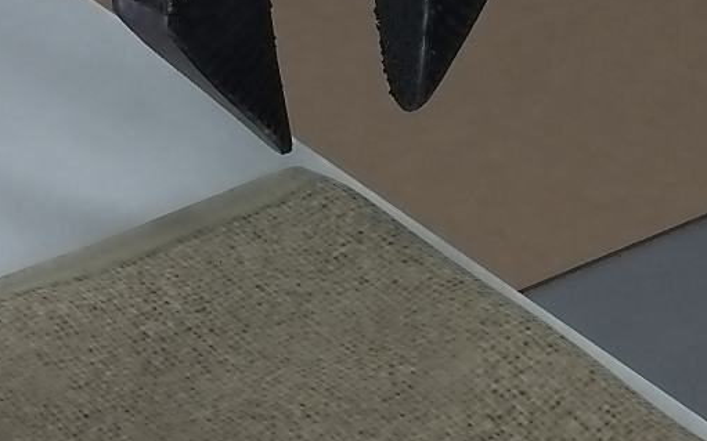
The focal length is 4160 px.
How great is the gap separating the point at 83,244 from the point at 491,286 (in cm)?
10.3

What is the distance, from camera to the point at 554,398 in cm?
92.5

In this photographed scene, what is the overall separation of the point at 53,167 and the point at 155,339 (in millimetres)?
91

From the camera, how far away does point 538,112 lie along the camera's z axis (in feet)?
8.344

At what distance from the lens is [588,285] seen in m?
2.392

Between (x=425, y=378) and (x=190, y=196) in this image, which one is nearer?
(x=425, y=378)

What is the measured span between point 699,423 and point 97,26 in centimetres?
22.5

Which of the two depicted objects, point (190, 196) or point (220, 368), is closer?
point (220, 368)

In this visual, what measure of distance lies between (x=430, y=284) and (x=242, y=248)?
0.049m

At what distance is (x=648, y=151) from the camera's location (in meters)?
2.509

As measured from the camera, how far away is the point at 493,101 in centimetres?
255.3

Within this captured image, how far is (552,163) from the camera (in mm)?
2494

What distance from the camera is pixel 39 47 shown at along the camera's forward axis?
3.523ft

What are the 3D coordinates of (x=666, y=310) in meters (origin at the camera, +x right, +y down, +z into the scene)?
(0.179, 0.051, 2.373)

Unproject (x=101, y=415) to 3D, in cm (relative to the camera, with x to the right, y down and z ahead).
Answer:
(-5.6, 4.3, 92.2)

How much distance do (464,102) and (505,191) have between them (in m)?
0.102

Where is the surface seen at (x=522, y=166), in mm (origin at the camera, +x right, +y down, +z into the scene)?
(101, -32, 2490)

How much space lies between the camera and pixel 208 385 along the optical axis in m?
0.934

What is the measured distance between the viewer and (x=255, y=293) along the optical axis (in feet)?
3.166

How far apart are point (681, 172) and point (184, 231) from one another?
4.997 feet
